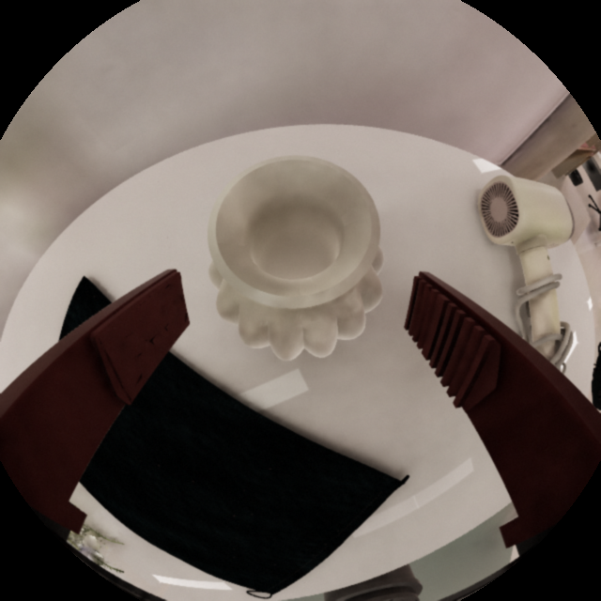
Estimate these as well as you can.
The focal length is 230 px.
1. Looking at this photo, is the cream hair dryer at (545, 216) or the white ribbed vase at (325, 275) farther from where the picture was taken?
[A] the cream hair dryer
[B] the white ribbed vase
[A]
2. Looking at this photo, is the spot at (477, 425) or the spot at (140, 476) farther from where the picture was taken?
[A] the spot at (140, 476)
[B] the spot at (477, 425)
[A]
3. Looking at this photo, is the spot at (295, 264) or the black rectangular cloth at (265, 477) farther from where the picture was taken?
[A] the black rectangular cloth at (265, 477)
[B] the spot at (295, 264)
[A]
